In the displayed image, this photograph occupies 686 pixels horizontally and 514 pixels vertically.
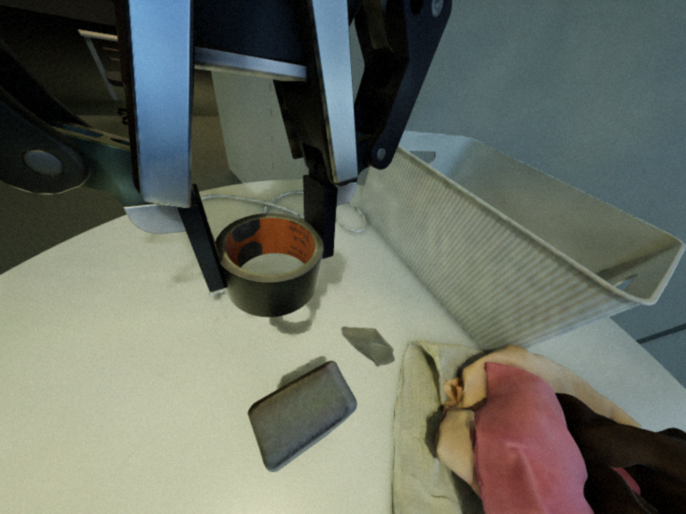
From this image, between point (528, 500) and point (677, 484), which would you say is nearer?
point (528, 500)

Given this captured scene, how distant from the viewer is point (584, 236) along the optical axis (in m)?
0.372

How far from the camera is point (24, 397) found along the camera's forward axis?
0.172 meters

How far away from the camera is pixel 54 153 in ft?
0.146

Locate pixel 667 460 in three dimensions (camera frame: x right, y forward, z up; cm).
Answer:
(25.6, 16.7, -16.0)

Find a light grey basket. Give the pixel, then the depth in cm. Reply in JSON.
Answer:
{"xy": [462, 243], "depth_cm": 27.6}

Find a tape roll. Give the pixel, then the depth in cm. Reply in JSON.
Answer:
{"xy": [246, 230], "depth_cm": 10.4}

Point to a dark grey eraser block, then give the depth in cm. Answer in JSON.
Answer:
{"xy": [282, 418], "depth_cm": 9.7}

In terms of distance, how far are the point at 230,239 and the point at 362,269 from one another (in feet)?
0.875

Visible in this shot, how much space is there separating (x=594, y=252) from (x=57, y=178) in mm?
592

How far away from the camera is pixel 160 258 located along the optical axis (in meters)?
0.285

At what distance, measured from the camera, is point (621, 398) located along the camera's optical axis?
11.13 inches

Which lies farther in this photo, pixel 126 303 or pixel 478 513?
pixel 126 303

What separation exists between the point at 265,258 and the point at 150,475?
0.232 metres

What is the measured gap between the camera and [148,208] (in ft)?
0.205

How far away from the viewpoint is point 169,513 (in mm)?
148

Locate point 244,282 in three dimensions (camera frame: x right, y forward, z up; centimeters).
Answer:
(-3.7, 7.9, -1.0)

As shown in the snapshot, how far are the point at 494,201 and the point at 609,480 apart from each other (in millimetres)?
458

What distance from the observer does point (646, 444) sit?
0.566 ft

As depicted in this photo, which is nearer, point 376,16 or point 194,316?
point 376,16
